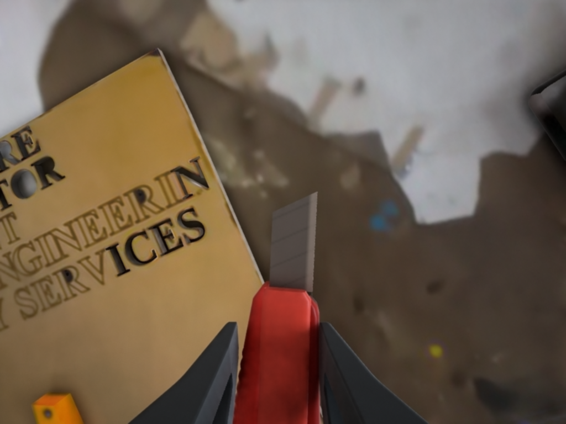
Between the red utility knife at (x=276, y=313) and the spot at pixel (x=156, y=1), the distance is 16.0 cm.
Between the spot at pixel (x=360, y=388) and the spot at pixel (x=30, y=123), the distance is 19.9 cm.
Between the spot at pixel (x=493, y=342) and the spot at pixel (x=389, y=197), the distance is 8.1 cm.
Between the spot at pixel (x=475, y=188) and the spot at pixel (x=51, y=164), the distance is 21.4 cm.
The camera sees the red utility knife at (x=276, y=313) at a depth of 10.1 cm.
